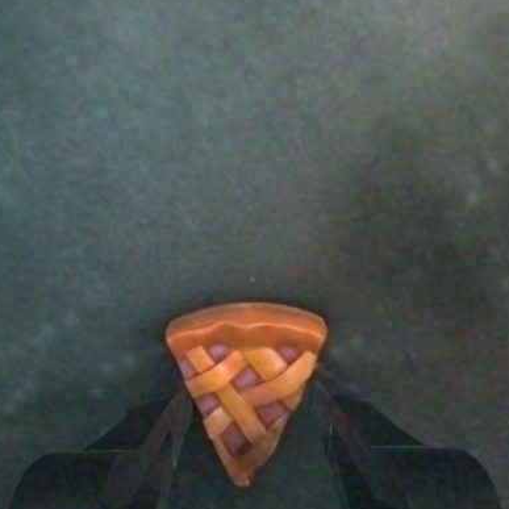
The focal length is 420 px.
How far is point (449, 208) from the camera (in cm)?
17.1
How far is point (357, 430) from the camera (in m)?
0.113
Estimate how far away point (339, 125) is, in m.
0.167
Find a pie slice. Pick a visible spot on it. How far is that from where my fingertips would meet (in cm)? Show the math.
Where the fingertips would meet: pixel (249, 388), depth ≈ 16.3 cm
Pie slice: pixel (249, 383), depth ≈ 15.1 cm
Ahead = object depth - fingertip depth = 15.1 - 16.3 = -1.2 cm
Right of the fingertips ≈ 0.0 cm
Down from the fingertips ≈ -0.7 cm
Distance = sqrt(ahead^2 + right^2 + down^2) = sqrt((-1.2)^2 + 0.0^2 + (-0.7)^2) = 1.4 cm
